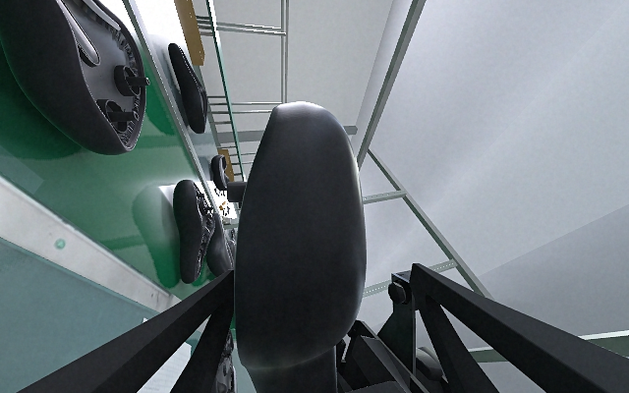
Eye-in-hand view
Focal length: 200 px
Q: Find the gripper displacement, left-right and up-down in the camera view, that aligns it with point x=120, y=59.
1. right 11.1 inches and up 6.0 inches
2. left 11.1 inches and down 6.0 inches
3. right 11.1 inches and down 6.0 inches
4. left 11.1 inches and up 6.0 inches
A: 4. left 11.1 inches and up 6.0 inches
Q: Find the gripper displacement, left-right and up-down in the camera view, that aligns it with point x=11, y=19.
1. left 10.2 inches and up 6.0 inches
2. right 10.2 inches and down 6.0 inches
3. right 10.2 inches and up 6.0 inches
4. left 10.2 inches and down 6.0 inches
A: 1. left 10.2 inches and up 6.0 inches
Q: Along the line the hand is pointing, how far ahead of the fingertips does point x=11, y=19 lie?
1. 9.6 inches
2. 5.2 inches
A: 2. 5.2 inches
